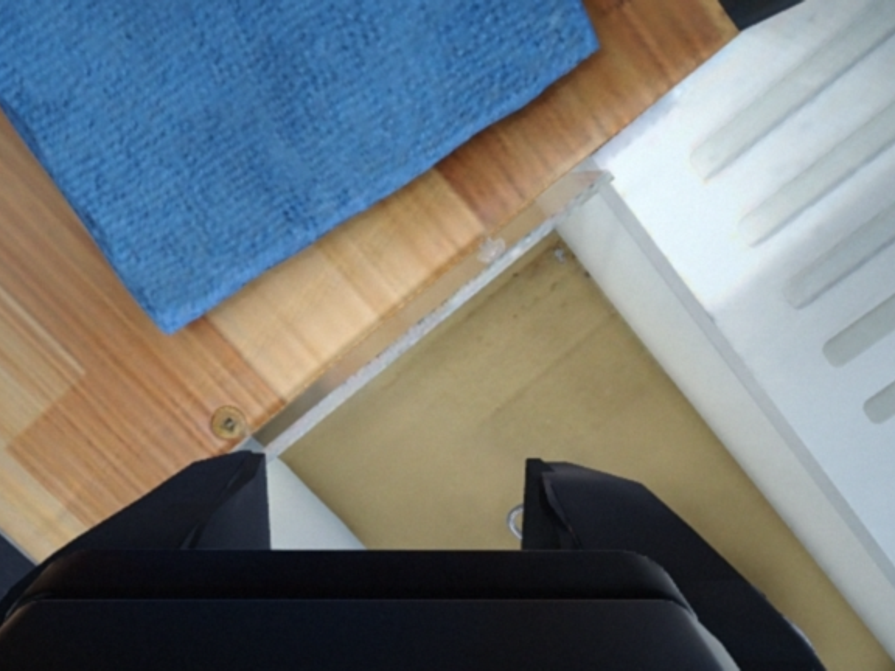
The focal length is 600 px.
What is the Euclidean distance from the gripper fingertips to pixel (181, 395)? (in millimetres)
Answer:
68
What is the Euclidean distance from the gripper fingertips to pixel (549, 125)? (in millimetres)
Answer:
84
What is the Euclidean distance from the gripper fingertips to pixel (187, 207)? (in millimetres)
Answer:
74
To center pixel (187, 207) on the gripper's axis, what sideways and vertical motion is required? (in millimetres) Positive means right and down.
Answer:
(-43, -46)
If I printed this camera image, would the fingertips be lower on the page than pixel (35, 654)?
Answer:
no
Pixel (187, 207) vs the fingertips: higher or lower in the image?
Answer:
higher
